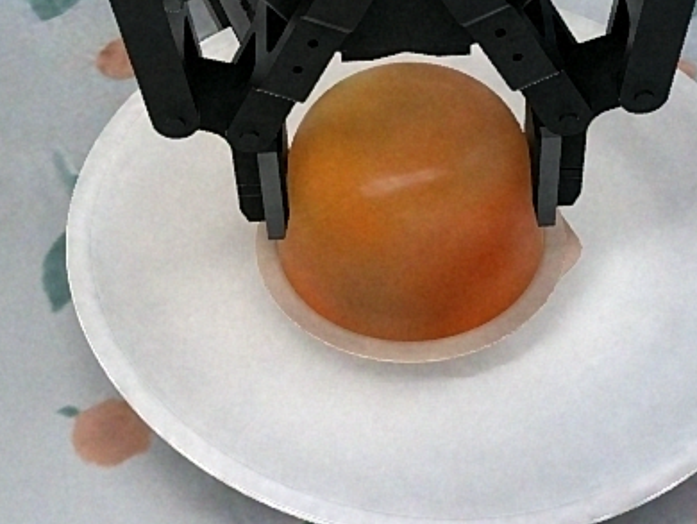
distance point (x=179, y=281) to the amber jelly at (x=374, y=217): 76mm
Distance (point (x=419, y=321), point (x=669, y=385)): 71mm
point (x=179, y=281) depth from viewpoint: 447mm
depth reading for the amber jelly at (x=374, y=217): 396mm
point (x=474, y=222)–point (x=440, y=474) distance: 66mm
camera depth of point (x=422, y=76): 416mm
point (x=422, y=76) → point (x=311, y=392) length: 89mm
